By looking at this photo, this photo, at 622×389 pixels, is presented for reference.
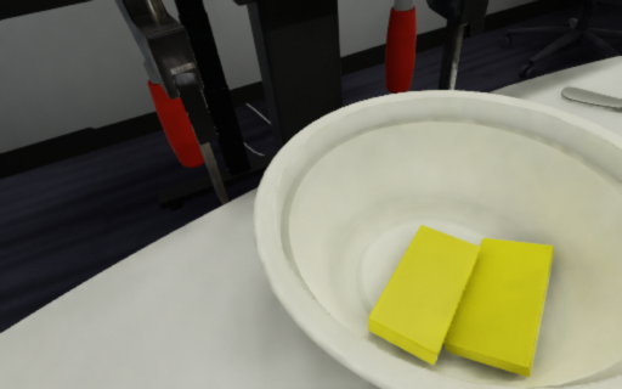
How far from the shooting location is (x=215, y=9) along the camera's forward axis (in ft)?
5.103

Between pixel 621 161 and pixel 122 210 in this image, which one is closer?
pixel 621 161

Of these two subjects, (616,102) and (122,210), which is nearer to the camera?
(616,102)

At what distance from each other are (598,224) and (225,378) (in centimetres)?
16.8

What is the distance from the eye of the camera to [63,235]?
1304 millimetres

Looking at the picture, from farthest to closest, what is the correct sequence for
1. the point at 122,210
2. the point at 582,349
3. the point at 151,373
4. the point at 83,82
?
the point at 83,82 → the point at 122,210 → the point at 151,373 → the point at 582,349

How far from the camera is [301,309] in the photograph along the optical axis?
0.354ft

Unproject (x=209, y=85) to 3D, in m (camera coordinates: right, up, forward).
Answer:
(-0.307, 0.329, 1.119)

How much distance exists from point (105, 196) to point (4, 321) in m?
0.525

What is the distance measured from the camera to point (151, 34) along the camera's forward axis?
0.569 feet

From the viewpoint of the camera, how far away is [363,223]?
8.06 inches

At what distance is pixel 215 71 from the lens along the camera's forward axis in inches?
43.32

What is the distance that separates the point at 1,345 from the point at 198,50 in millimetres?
1008

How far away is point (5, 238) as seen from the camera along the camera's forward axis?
1.318m

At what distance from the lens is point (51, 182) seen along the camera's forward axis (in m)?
1.537

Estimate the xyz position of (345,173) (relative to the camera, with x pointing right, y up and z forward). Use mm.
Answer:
(18, 11, 193)

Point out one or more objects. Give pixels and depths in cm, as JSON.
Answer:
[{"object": "silver spoon", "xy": [593, 96], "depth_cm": 28.0}, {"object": "yellow block", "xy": [437, 293], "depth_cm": 15.9}]

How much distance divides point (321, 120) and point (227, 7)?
1623mm
